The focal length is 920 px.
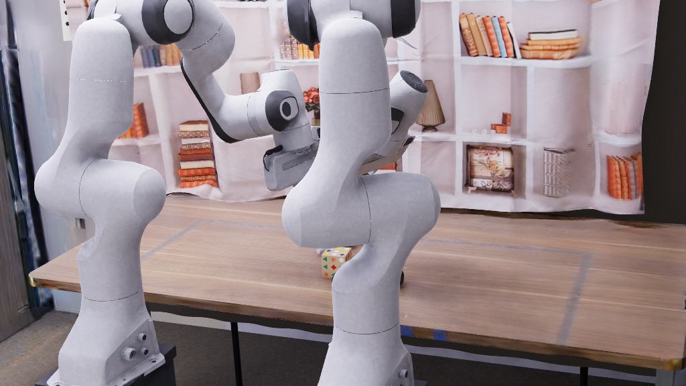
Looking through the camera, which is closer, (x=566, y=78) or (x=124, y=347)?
(x=124, y=347)

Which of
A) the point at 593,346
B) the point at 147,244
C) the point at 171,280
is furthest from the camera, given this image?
the point at 147,244

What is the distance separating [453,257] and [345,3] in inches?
36.14

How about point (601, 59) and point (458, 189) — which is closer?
point (601, 59)

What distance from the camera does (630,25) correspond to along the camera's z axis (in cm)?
220.1

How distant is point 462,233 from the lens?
7.708 ft

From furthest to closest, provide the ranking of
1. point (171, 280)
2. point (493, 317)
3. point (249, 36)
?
point (249, 36) → point (171, 280) → point (493, 317)

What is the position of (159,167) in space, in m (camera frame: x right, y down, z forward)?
(-0.547, -0.075, 2.758)

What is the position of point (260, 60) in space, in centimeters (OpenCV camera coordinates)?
(-23.0, -36.8, 257.5)

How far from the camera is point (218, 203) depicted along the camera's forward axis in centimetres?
267.3

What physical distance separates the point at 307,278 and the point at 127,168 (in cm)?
64.2

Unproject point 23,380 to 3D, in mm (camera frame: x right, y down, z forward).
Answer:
(-1217, 712, 3517)

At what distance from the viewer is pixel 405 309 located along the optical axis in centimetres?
193.1

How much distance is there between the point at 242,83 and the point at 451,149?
61.6cm

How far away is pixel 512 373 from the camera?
11.166 feet

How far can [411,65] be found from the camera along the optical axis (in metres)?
2.418

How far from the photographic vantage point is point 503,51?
2.331 metres

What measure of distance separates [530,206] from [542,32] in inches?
17.91

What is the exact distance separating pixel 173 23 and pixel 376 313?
0.613m

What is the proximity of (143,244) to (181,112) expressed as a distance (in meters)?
0.495

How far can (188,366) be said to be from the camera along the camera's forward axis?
3562 millimetres

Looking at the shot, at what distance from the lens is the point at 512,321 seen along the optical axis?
73.14 inches

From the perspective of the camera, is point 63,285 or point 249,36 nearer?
point 63,285
